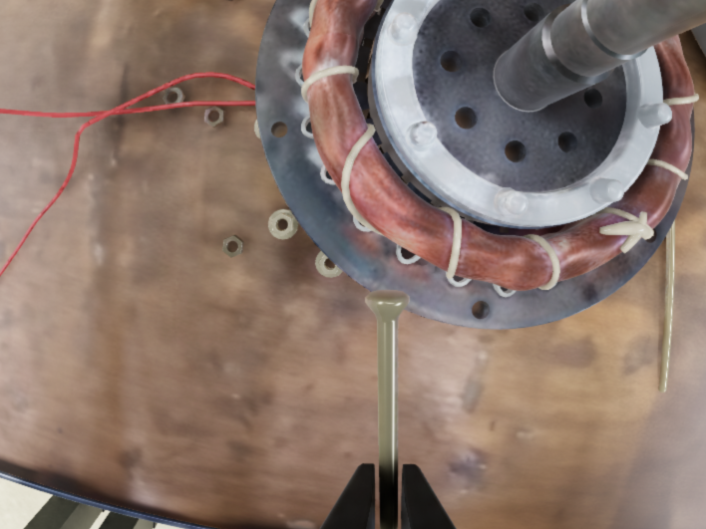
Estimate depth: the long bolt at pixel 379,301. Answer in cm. about 8.9 cm
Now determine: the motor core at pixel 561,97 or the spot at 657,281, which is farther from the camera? the spot at 657,281
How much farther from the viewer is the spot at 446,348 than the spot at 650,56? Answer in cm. about 8.4 cm
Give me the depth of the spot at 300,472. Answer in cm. about 19.8 cm
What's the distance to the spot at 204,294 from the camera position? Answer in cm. about 18.9 cm
